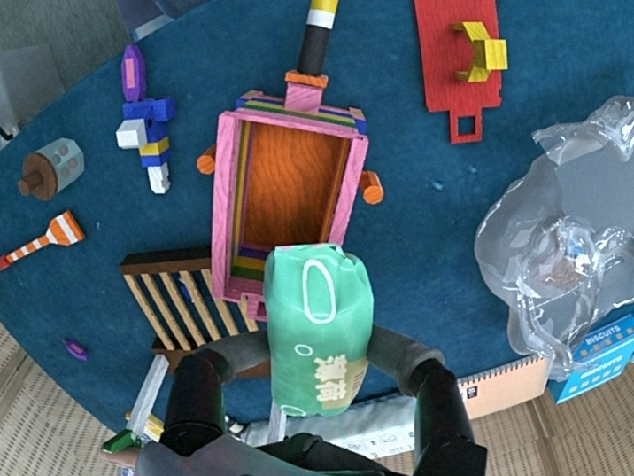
The real-world distance between the jar near (65, 159) and the red slab near (451, 66) is approximately 37 cm.
The distance between the camera and the brown slatted rack near (154, 261) comes out to 33 cm.
The spot at pixel (186, 15) appears at a camera distance of 22 cm.
